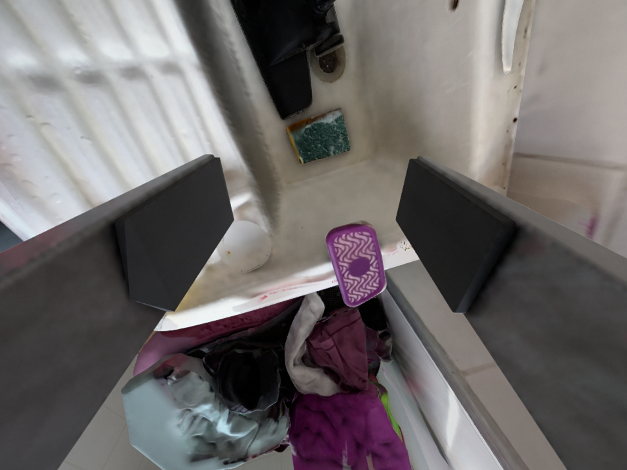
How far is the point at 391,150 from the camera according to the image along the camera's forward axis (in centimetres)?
40.1

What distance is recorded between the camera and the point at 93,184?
21.6 cm

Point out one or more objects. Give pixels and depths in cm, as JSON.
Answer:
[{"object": "off-white cloth", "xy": [302, 384], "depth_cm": 41.8}, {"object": "pale grey-green clothing", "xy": [173, 388], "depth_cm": 33.7}, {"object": "black vacuum floor nozzle", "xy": [279, 10], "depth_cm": 32.1}, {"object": "black garment", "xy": [244, 384], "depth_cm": 35.1}, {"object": "maroon cloth", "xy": [340, 361], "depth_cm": 40.6}]

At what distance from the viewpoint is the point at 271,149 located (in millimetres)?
446

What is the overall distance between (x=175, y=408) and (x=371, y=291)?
1.158 feet

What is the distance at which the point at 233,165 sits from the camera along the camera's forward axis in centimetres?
28.0

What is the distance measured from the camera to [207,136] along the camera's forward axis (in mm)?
255

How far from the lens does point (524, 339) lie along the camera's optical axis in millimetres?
40

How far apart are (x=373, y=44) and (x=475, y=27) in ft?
0.689

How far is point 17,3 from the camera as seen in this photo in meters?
0.169

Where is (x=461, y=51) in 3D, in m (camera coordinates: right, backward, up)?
(0.141, -0.201, 0.174)

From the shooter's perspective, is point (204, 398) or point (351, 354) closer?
point (204, 398)

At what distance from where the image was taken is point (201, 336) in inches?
18.50

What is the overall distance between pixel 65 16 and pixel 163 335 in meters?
0.520

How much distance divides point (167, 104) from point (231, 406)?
416mm

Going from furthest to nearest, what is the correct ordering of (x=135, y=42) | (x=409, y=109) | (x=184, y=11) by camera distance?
(x=409, y=109)
(x=184, y=11)
(x=135, y=42)

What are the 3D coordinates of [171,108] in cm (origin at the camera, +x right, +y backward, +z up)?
(-15.0, -23.3, 13.4)

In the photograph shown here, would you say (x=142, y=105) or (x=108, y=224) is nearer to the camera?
(x=108, y=224)
